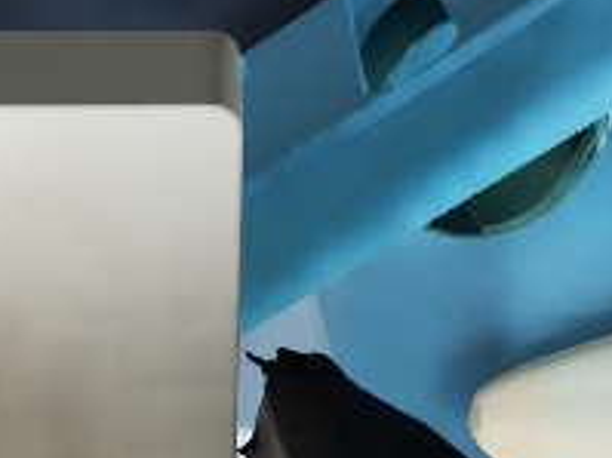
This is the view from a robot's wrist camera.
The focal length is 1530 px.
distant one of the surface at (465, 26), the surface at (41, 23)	the surface at (41, 23)
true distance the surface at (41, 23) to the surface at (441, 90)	13.3 centimetres
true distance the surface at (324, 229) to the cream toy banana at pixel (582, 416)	15.2 centimetres
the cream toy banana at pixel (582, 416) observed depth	27.8 centimetres
